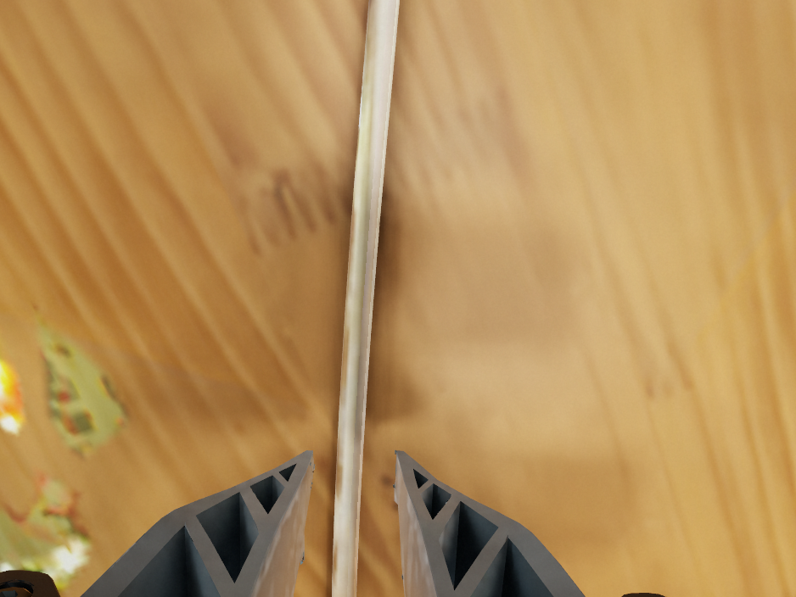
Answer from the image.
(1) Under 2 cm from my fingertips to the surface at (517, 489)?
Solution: No
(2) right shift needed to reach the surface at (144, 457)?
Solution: No
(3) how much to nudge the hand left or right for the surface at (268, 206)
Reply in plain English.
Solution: It's 1.8 cm to the left.
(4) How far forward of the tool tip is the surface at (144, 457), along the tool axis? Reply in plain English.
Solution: Something like 1.4 cm.
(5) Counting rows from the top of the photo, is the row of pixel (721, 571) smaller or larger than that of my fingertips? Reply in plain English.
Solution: The row number is larger for pixel (721, 571).
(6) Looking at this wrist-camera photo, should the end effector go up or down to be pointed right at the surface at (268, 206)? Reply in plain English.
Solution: It's up.
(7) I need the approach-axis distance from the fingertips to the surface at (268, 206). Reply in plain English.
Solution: Around 1.2 cm to go.
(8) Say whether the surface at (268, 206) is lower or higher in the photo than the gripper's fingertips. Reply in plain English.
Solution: The surface at (268, 206) is higher in the photo.
